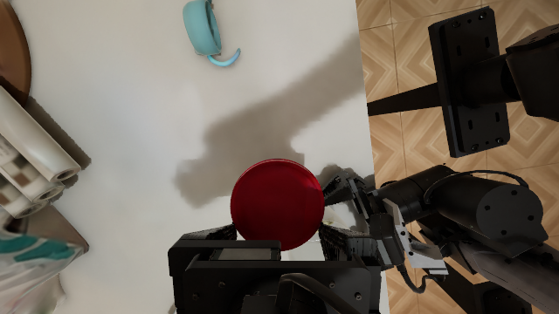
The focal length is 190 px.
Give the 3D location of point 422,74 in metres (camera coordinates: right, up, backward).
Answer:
(0.738, 0.427, -0.998)

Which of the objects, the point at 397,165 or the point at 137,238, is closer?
the point at 137,238

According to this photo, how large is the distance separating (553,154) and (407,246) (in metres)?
1.599

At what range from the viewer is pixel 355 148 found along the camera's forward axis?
31.8 cm

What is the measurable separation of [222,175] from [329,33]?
28.2 cm

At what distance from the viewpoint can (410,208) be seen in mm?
253

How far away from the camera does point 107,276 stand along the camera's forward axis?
0.360m

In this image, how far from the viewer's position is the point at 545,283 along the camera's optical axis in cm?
17.0

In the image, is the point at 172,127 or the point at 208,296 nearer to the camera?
the point at 208,296

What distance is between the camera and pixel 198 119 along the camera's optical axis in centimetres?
31.5

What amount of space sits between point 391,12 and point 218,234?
1.275m

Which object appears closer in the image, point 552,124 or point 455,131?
point 455,131

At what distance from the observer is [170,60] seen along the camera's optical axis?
0.993 feet

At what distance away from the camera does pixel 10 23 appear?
0.941ft

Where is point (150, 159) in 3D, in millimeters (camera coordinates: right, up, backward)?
(-218, -4, -326)

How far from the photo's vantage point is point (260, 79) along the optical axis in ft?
0.999

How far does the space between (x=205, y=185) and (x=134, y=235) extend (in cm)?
16.3
